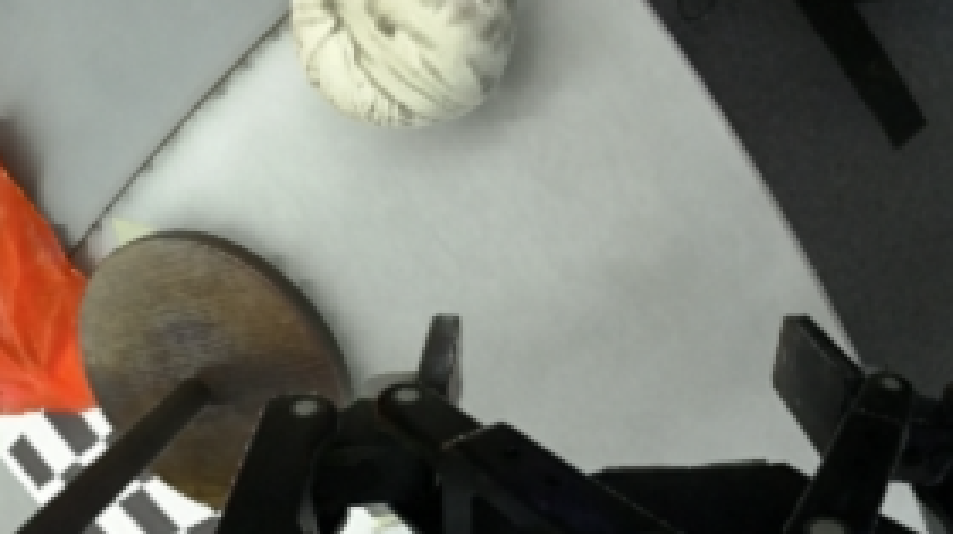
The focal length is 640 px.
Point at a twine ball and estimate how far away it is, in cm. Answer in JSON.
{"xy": [406, 8], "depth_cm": 18.6}
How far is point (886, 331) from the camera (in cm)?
99.4
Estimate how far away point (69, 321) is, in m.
0.317
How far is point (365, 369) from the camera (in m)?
0.304
